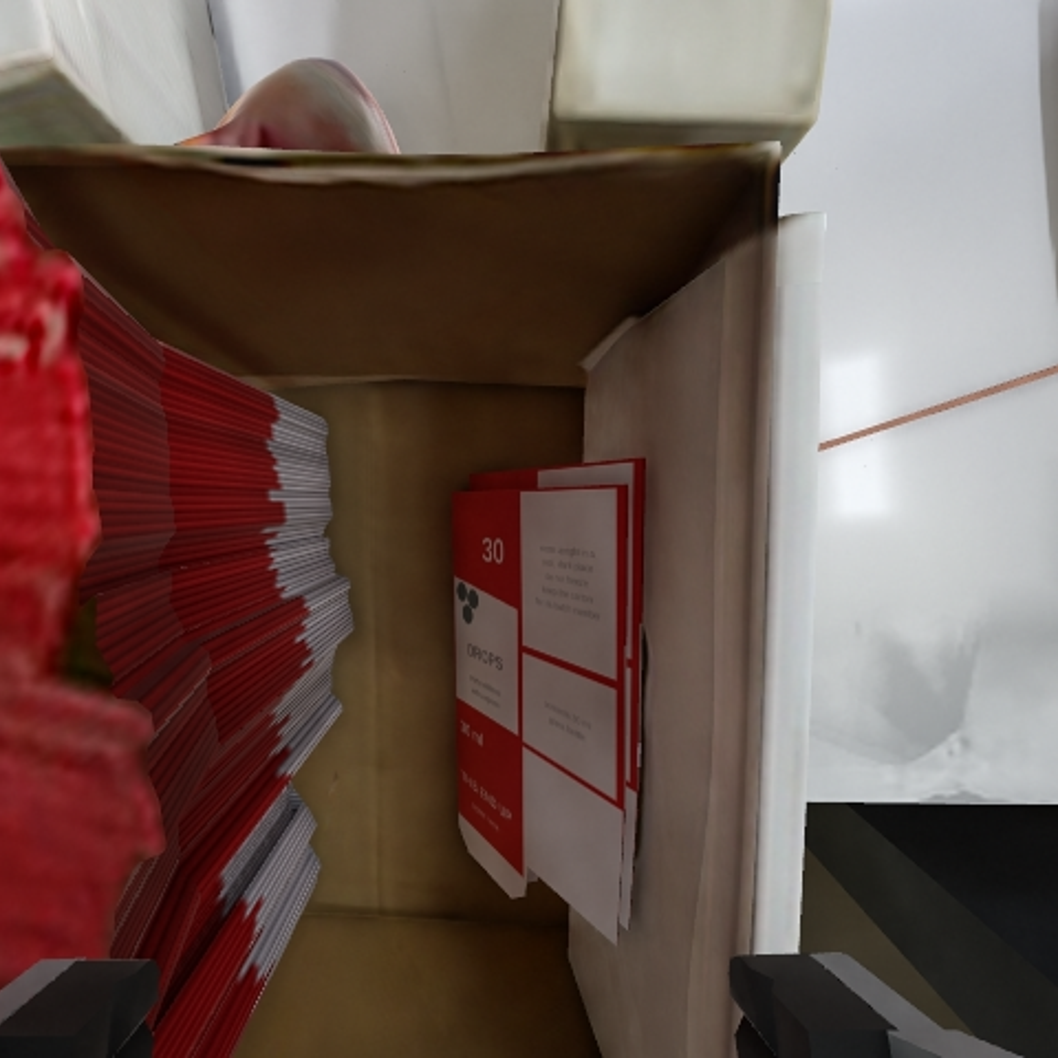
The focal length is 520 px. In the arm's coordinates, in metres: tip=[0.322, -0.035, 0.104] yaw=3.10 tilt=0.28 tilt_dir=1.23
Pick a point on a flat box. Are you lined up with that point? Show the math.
Flat box: pixel (541, 560)
Going straight down, the gripper lands at: (482, 654)
Offset right in the picture: about 0.024 m
Offset up in the picture: about 0.047 m
Picture right, in the arm's axes = (cos(yaw), sin(yaw)) = (cos(3.10), sin(3.10)) = (-0.999, 0.042)
Picture up, in the arm's axes = (-sin(yaw), cos(yaw)) = (-0.042, -0.999)
Move = offset right * picture right + offset up * picture up = 0.024 * (-0.999, 0.042) + 0.047 * (-0.042, -0.999) = (-0.026, -0.046) m
New position = tip + move = (0.322, -0.035) + (-0.026, -0.046) = (0.296, -0.081) m
Distance to move = sqrt((-0.026)^2 + (-0.046)^2) = 0.053 m
Lined up (within 0.02 m)? 0.053 >= 0.02, so no
